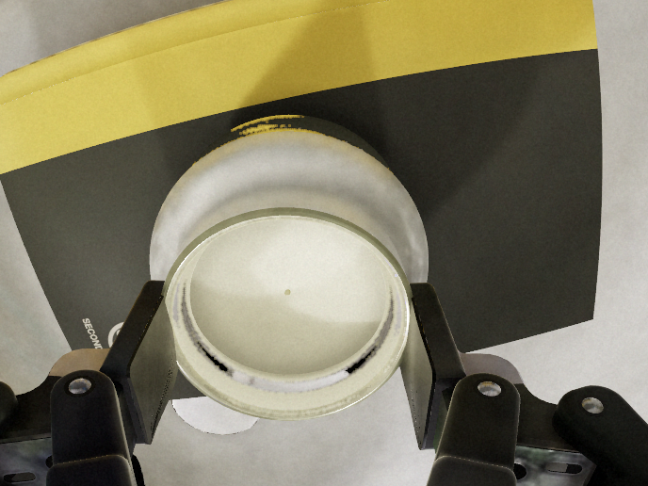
Looking through the camera, the candle container at (286, 221) is about 12.3 cm away.
A gripper closing on the candle container at (286, 221) needs an opening of about 6.8 cm.
